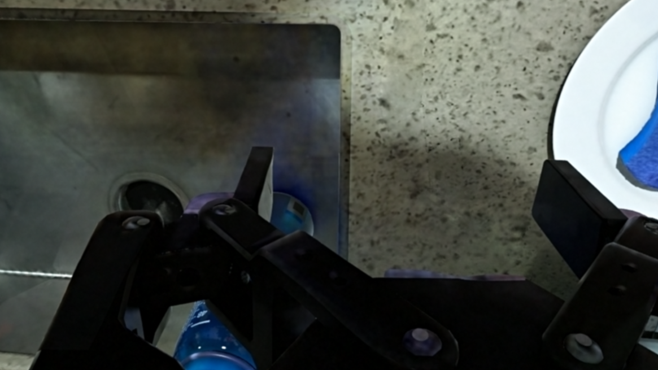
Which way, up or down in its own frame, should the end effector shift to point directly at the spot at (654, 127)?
down
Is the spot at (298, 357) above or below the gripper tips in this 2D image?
below
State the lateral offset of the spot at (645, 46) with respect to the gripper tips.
right by 18.8 centimeters
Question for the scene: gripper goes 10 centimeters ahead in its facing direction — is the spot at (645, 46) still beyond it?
yes
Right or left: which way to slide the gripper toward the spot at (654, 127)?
right
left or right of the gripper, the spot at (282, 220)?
left
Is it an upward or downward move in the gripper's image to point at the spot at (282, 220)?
down
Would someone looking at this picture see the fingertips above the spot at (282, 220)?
yes
